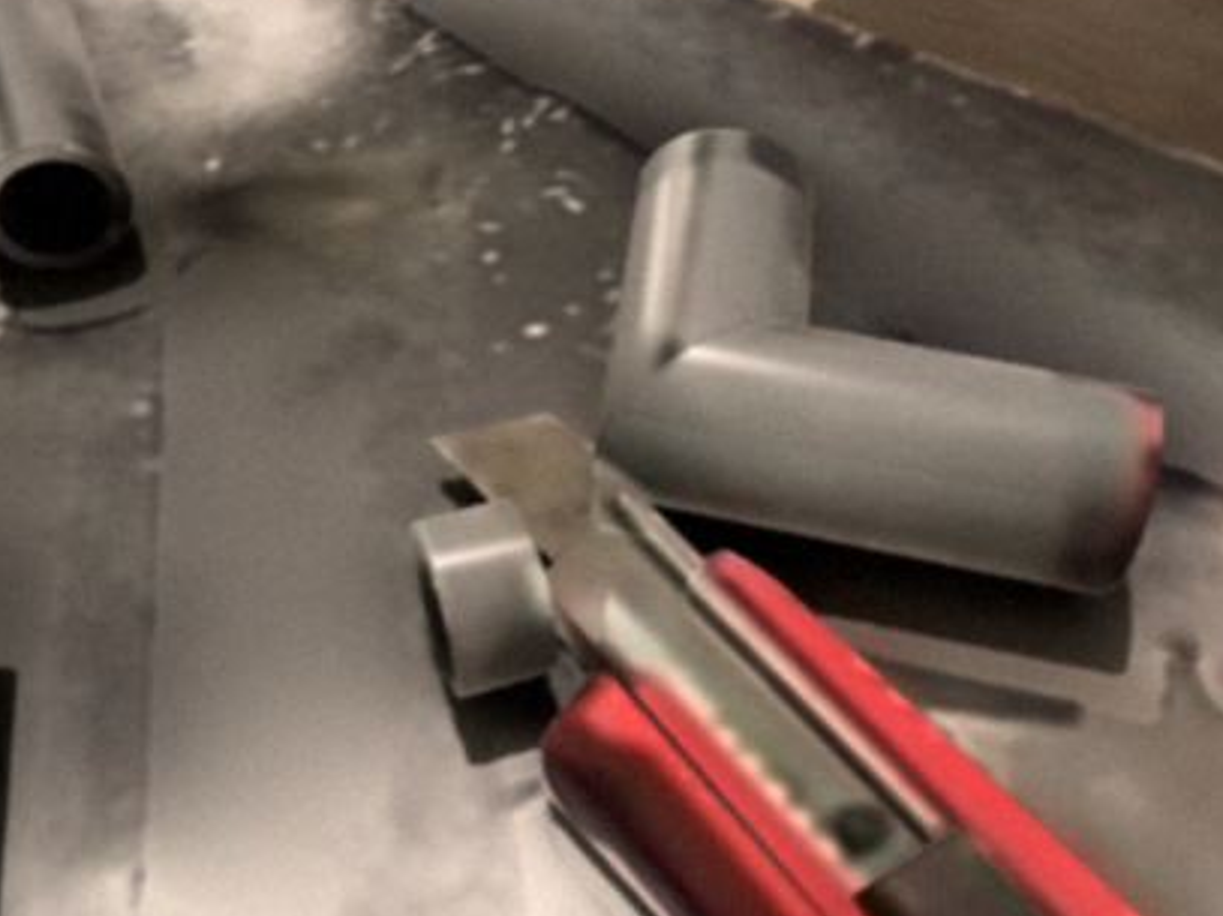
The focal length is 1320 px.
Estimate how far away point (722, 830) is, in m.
0.14
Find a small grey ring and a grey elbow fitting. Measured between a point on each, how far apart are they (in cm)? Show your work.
Small grey ring: pixel (497, 641), depth ≈ 14.7 cm
Grey elbow fitting: pixel (1029, 436), depth ≈ 15.5 cm
Difference in the image plane ≈ 6.6 cm
Depth difference = 15.5 − 14.7 = 0.8 cm
Distance = √(difference in the image plane² + depth difference²) = √(6.6² + 0.8²) = 6.6 cm
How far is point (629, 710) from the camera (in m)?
0.15
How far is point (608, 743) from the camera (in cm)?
14.6
